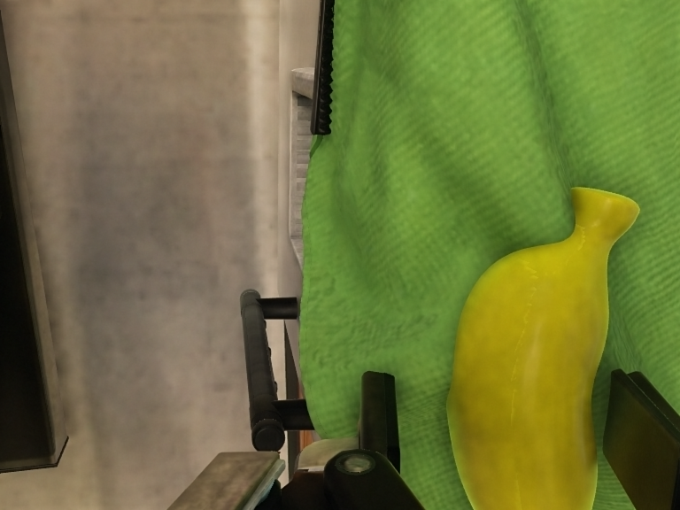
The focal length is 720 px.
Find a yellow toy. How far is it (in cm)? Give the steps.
Pixel: (530, 417)
Endpoints: (456, 337), (600, 359)
Span in pixels = √((600 − 456)² + (359 − 337)²) = 146 px
Actual span ≈ 2.9 cm
Distance from the camera = focal length × actual span ÷ span in pixels = 720 × 2.9 ÷ 146 = 14.3 cm
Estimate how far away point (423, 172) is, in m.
0.160
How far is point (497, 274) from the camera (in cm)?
15.1
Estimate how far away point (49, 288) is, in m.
0.730
